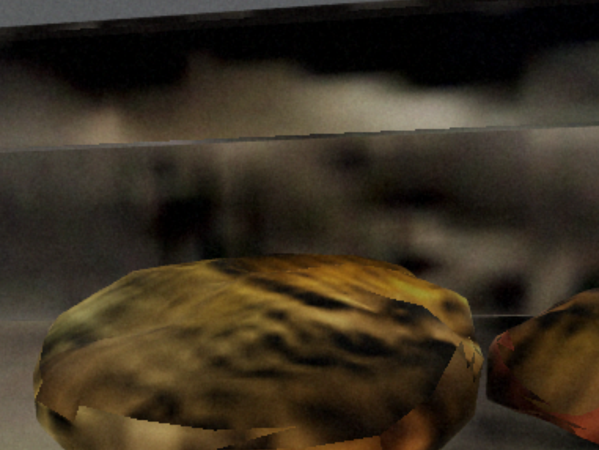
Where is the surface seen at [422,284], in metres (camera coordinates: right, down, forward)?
(0.020, 0.010, 0.153)

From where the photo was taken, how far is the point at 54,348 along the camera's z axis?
127 millimetres

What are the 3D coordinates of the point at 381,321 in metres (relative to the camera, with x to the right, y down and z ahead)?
(0.011, 0.013, 0.125)

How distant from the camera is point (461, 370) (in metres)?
0.117

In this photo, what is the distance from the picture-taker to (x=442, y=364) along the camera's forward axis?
0.378 feet

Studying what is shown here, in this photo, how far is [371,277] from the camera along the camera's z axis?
14.8 cm

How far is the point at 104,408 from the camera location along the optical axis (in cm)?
10.5

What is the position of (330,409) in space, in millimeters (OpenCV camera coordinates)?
(3, 20, 103)

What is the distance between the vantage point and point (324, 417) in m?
0.102

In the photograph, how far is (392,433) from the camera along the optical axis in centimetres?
10.4

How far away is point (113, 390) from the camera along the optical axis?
107mm

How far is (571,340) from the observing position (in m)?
0.123
